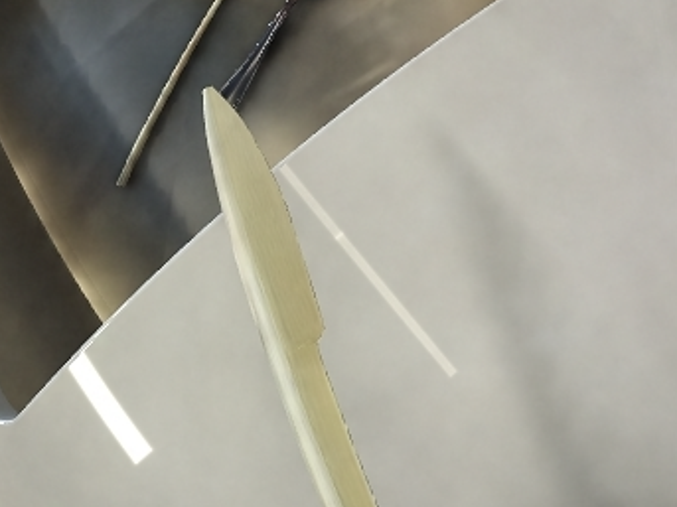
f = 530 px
From the viewpoint of this photo, the spot at pixel (539, 210) is 0.186 m away.
From where the picture was taken, the pale utensil seen at (283, 316) is about 0.113 m away.
From the viewpoint of this photo, the spot at pixel (419, 93) is 0.197 m away.
The distance from the pale utensil seen at (283, 316) to the spot at pixel (476, 419) is 0.102 m.
Looking at the spot at pixel (476, 419) and the spot at pixel (429, 24), what sits nearer the lens is the spot at pixel (476, 419).
The estimated distance from the spot at pixel (664, 72) to the spot at pixel (419, 93) is 0.107 m.
Looking through the camera, the spot at pixel (664, 72) is about 0.185 m away.
